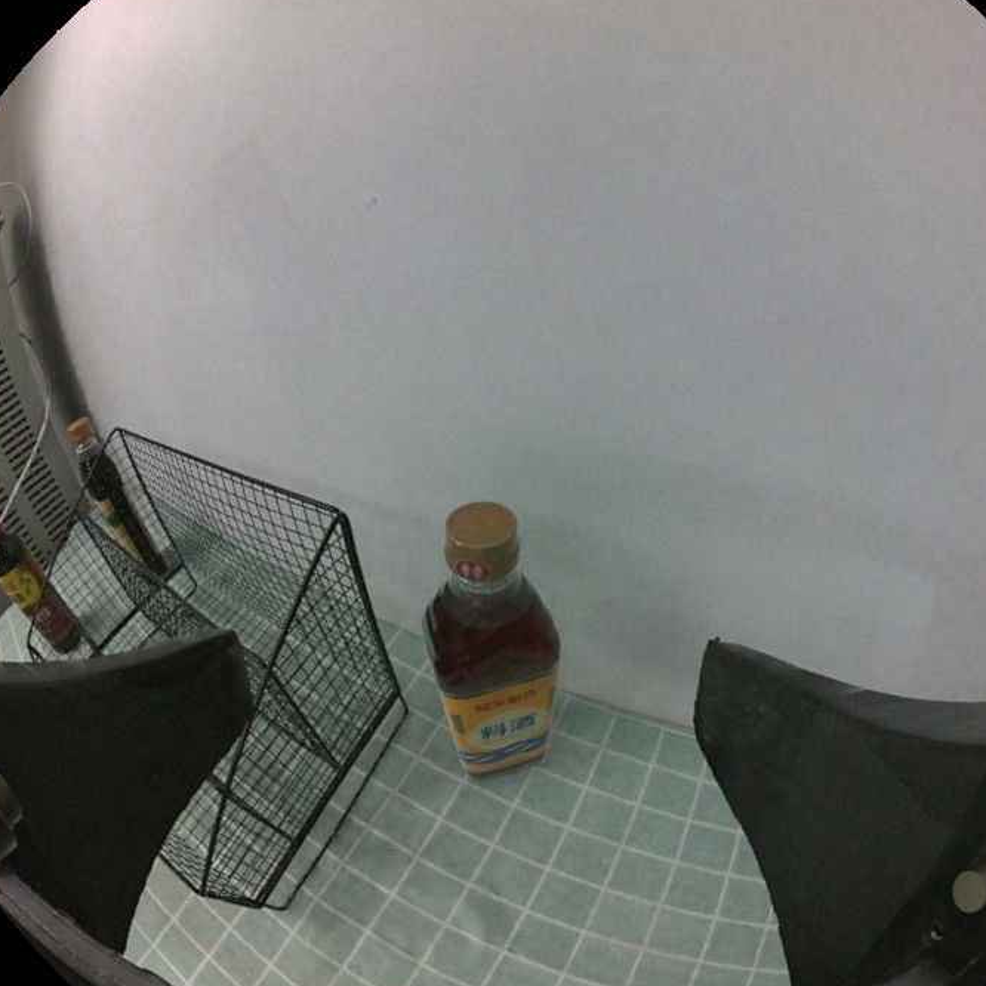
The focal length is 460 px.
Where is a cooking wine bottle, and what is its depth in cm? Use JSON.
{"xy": [487, 672], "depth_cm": 22.4}
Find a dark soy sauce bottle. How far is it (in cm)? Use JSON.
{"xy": [27, 576], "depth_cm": 30.3}
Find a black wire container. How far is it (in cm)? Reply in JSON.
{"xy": [262, 666], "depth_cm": 20.5}
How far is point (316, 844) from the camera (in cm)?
27.3
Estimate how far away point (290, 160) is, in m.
0.205
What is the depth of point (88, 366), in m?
0.512
